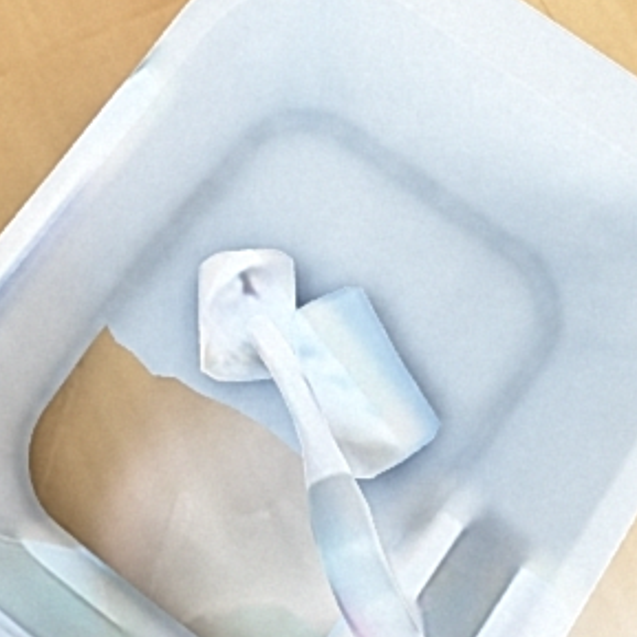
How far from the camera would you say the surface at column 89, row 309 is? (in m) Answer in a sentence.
The surface at column 89, row 309 has a depth from the camera of 0.51 m.
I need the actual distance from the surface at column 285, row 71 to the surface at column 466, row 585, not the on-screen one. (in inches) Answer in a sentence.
The actual distance between the surface at column 285, row 71 and the surface at column 466, row 585 is close to 10 in.
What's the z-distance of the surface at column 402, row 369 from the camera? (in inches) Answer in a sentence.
The estimated depth of the surface at column 402, row 369 from the camera is 20 in.
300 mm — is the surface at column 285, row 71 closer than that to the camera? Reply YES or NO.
NO
